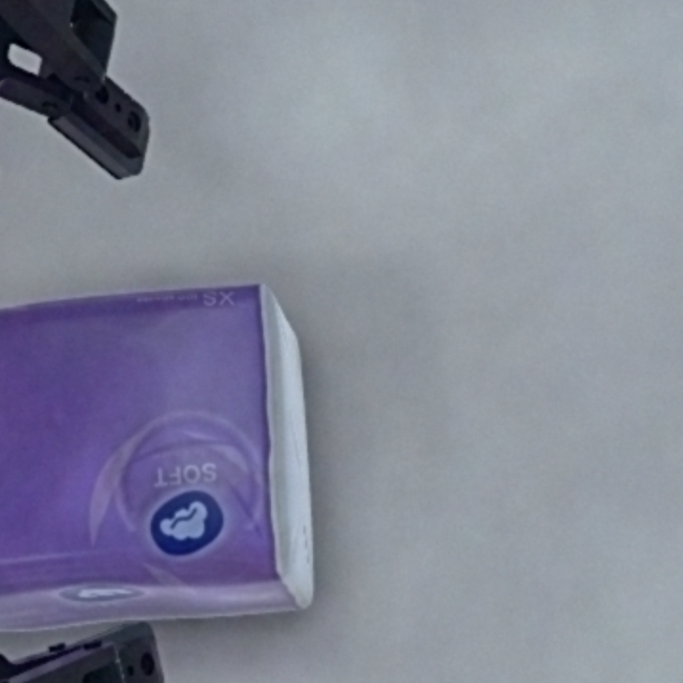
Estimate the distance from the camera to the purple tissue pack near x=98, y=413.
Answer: Roughly 82.9 centimeters
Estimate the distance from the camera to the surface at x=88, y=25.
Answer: Roughly 75.2 centimeters
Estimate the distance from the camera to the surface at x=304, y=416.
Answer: Roughly 87.7 centimeters
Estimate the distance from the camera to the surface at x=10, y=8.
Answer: Roughly 72.2 centimeters
